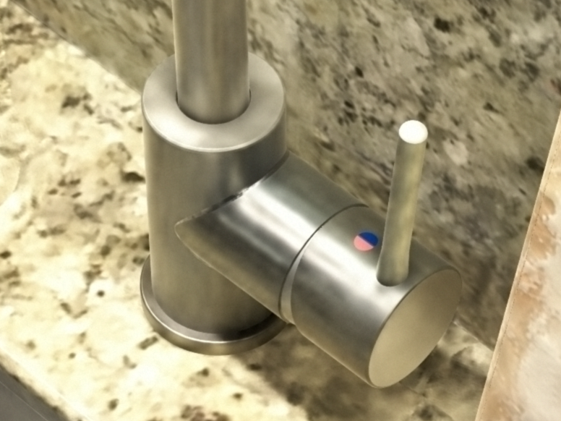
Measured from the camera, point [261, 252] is 0.93 meters away.
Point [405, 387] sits 0.99 meters from the camera.
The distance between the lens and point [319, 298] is 0.92 meters.
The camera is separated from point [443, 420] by 0.98 meters.
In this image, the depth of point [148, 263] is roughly 1.01 meters.
